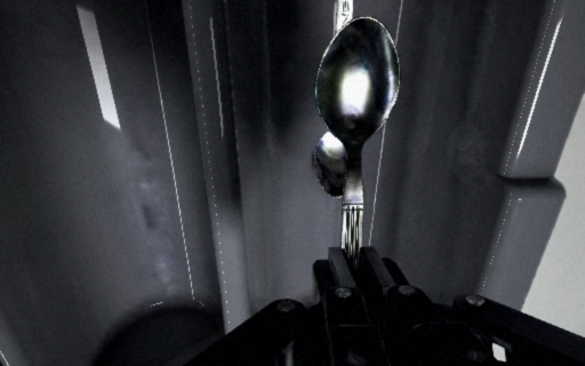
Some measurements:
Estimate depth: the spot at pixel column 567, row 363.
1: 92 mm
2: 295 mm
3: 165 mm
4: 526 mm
1: 92 mm

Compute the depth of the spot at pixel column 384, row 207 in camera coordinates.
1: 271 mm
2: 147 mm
1: 271 mm

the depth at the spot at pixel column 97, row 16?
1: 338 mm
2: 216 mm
2: 216 mm

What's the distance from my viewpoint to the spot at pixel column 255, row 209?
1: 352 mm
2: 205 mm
2: 205 mm

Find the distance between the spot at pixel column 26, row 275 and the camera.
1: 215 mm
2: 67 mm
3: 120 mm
1: 215 mm

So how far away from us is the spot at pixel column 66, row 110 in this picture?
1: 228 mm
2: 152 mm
1: 228 mm

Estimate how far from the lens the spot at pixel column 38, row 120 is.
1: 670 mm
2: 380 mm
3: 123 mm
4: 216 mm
4: 216 mm

